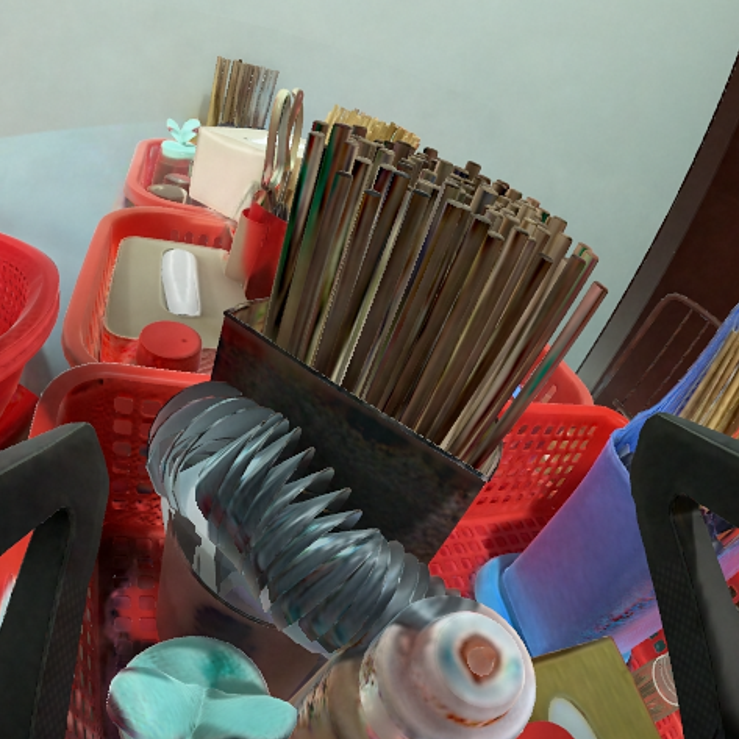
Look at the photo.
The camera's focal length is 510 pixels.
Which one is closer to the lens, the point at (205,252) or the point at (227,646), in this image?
the point at (227,646)
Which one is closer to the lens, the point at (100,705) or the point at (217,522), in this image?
the point at (217,522)
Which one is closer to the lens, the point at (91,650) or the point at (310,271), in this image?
the point at (310,271)
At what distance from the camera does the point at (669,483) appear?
7.3 cm
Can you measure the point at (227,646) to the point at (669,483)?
15.2 cm
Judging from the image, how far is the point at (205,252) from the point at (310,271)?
32.6 cm
